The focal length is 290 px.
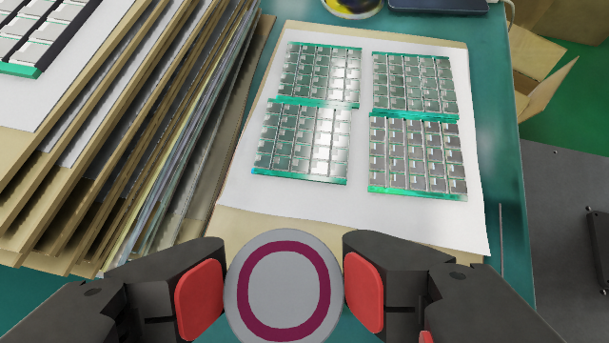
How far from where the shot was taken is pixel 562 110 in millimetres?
1313

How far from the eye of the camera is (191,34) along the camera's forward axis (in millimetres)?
238

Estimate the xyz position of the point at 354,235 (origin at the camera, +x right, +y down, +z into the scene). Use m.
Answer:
(0.028, 0.037, 0.164)

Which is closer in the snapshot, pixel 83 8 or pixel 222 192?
pixel 83 8

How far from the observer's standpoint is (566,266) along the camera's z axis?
0.619 metres

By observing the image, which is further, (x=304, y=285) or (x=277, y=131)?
(x=277, y=131)

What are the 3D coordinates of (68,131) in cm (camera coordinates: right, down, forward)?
(-13.3, -2.2, 16.3)

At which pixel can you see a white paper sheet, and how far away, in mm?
[296, 193], 304 mm

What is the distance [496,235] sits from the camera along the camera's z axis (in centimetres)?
29.2

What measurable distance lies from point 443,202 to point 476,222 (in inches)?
1.40

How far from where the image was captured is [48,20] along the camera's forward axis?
0.181 meters

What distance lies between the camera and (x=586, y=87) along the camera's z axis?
4.516ft

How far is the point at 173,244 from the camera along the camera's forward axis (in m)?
0.282

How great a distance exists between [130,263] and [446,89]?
37.5 cm

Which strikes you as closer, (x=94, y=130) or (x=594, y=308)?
(x=94, y=130)

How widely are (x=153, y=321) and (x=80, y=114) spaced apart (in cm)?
12.4

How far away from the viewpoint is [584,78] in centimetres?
140.0

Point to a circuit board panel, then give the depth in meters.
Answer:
[451, 143], 0.326 meters

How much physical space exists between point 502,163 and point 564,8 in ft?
5.517
